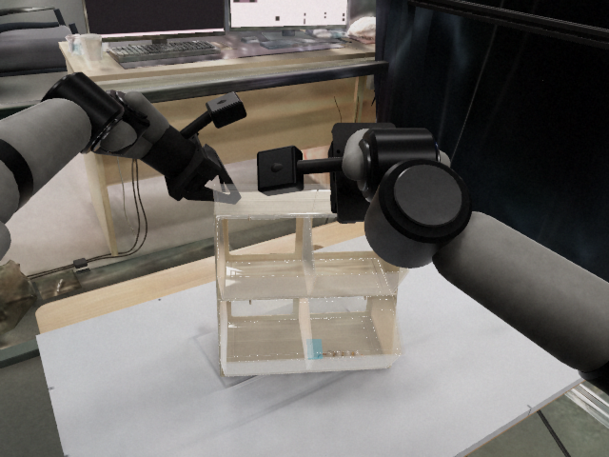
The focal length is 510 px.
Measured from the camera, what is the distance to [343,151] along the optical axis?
0.51 m

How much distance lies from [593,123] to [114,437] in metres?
1.59

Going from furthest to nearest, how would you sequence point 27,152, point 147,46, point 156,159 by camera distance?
point 147,46, point 156,159, point 27,152

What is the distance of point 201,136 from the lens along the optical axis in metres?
2.14

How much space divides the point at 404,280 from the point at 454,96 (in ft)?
4.25

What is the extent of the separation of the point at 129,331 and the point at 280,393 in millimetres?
280

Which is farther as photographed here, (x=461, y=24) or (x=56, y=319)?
(x=461, y=24)

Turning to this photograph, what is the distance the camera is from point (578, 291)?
0.32 meters

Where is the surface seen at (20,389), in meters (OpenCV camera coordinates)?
(-0.873, 0.496, 1.580)

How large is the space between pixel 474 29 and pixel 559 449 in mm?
1426

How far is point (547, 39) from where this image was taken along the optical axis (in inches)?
65.07

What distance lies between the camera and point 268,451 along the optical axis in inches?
26.45

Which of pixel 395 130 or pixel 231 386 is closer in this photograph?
pixel 395 130

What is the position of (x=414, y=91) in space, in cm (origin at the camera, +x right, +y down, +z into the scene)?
(46.7, -58.1, 218.5)

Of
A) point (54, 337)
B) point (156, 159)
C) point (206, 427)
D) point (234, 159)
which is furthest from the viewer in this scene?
point (234, 159)

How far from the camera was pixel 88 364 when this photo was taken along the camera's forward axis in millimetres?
786

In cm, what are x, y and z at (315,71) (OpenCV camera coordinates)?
(3.8, -54.5, 179.0)

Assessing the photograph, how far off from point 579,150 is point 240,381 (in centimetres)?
141.0

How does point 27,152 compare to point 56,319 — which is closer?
point 27,152

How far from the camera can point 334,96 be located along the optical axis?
7.636 feet

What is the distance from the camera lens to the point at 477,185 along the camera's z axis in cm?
203.4

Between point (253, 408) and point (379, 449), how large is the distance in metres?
0.18

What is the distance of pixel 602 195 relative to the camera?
5.260 ft
